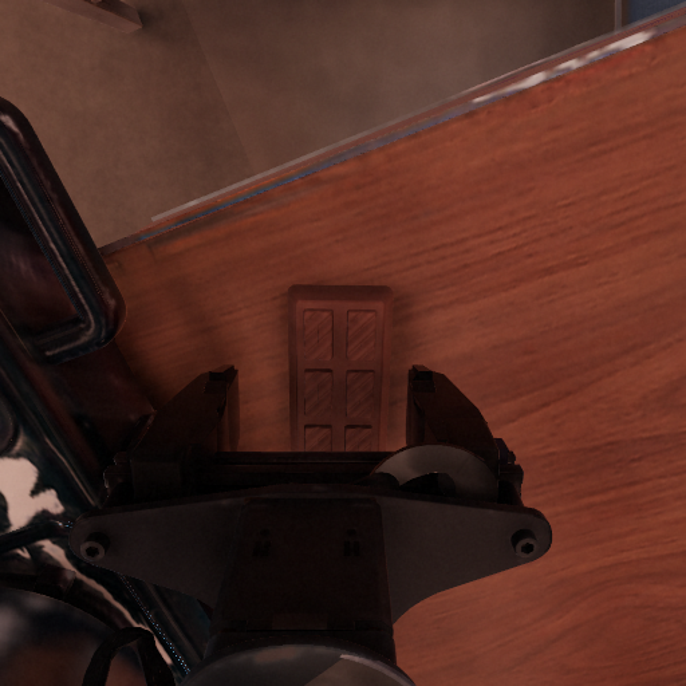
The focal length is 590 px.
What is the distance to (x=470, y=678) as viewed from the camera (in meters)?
0.258

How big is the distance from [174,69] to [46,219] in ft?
2.555

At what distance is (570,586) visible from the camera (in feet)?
0.785

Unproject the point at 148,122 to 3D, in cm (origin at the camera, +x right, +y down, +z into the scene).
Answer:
(-28.1, -31.7, 84.6)

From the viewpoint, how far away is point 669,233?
7.36 inches

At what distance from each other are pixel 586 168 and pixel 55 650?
7.95 inches

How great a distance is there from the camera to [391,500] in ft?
0.397

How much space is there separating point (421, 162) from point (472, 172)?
0.016m

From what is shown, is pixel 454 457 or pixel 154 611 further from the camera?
pixel 154 611

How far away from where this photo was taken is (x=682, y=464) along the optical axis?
0.218 m

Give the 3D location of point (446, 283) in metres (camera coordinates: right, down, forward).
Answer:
(0.034, -0.020, 0.193)

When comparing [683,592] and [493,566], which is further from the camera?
[683,592]

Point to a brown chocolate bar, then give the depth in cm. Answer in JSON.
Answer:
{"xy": [332, 403], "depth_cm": 19.6}

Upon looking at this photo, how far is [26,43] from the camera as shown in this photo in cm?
80.9

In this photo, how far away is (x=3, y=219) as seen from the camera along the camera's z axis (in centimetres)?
16.4

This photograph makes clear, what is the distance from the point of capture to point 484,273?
0.629 feet

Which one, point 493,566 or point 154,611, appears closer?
point 493,566

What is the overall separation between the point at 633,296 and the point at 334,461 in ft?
0.388
